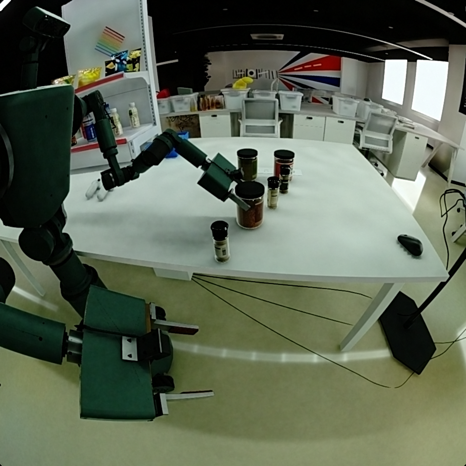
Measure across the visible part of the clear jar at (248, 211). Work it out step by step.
Actual size ≈ 8.0 cm
Endpoints: (236, 211), (263, 211)
Size in pixels = 263 − 236 = 27 px
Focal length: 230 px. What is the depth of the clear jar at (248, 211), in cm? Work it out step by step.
Depth = focal length × actual size ÷ size in pixels = 230 × 8.0 ÷ 27 = 68.1 cm
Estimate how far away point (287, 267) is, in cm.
55.3
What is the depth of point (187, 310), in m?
1.309
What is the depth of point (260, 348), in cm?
110.0
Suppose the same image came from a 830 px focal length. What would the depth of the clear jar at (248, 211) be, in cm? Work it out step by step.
Depth = focal length × actual size ÷ size in pixels = 830 × 8.0 ÷ 27 = 245.9 cm
